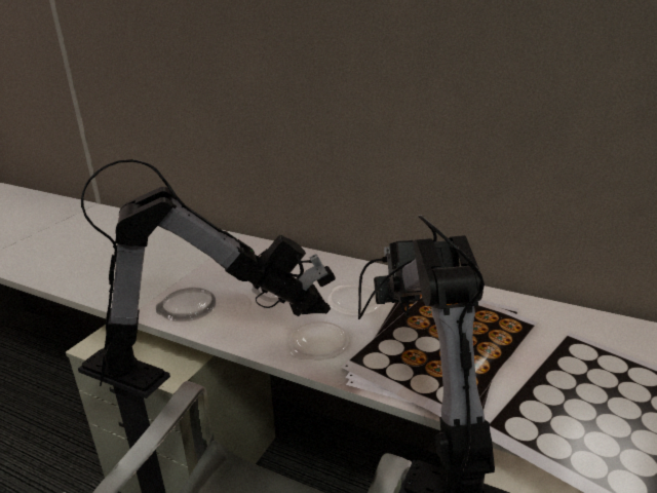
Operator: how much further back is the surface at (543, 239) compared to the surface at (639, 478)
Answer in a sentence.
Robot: Depth difference is 0.47 m.
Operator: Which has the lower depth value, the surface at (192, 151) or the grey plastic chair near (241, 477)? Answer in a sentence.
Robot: Pretty sure it's the grey plastic chair near (241, 477).
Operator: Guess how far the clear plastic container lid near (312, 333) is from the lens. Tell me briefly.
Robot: Estimated at 1.43 m.
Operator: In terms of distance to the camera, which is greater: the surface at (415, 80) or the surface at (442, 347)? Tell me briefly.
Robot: Farther: the surface at (415, 80)
